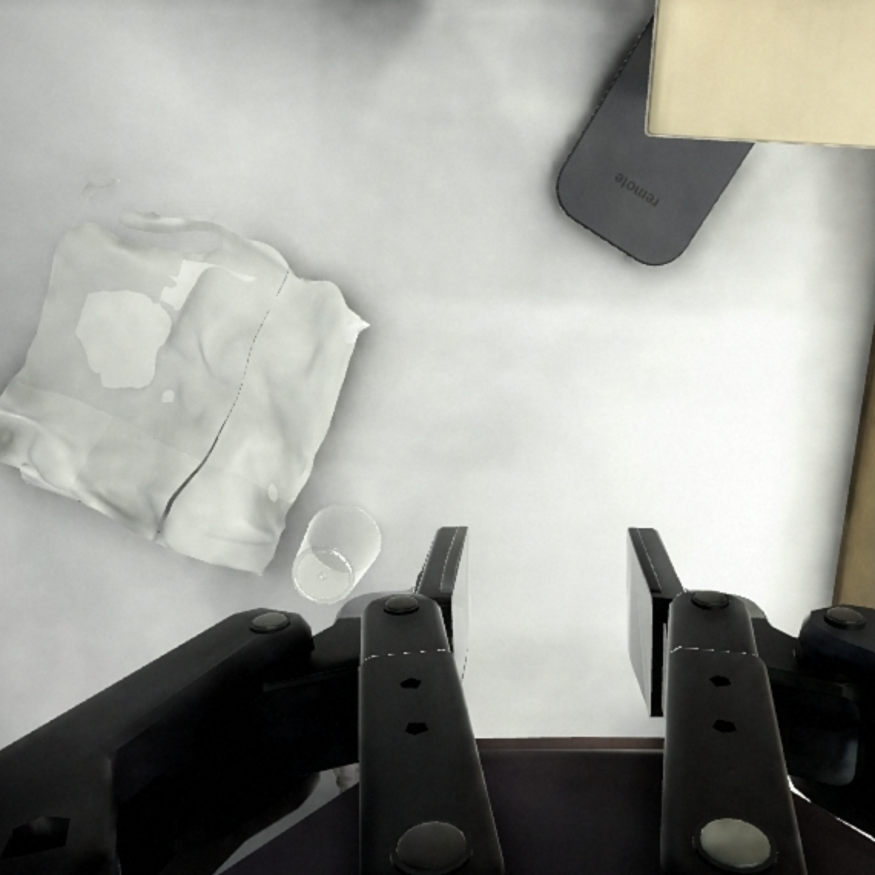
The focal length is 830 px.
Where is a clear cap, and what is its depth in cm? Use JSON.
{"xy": [332, 550], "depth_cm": 27.3}
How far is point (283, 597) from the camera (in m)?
0.314
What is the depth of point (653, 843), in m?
0.079
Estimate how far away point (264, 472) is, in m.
0.288
